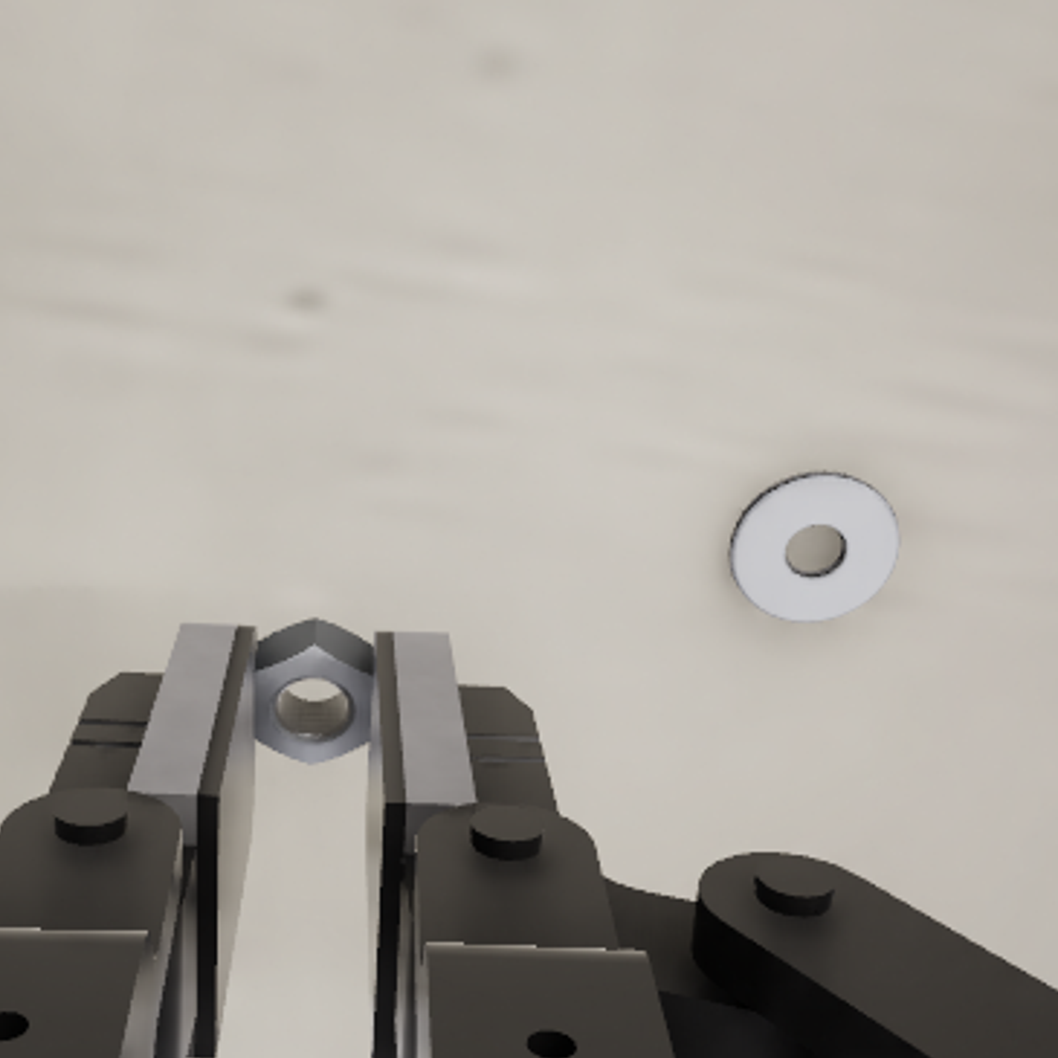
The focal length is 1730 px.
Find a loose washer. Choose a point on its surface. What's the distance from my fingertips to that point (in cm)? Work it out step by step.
Where the fingertips would meet: pixel (310, 758), depth: about 15.4 cm
Loose washer: pixel (859, 563), depth: about 20.8 cm
Forward = object depth - fingertip depth = 20.8 - 15.4 = 5.4 cm
Right of the fingertips: about 6.4 cm
Down from the fingertips: about -1.7 cm
Distance = sqrt(forward^2 + right^2 + down^2) = sqrt(5.4^2 + 6.4^2 + (-1.7)^2) = 8.5 cm
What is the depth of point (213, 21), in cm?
18.0
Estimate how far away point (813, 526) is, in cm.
20.8
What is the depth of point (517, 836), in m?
0.113
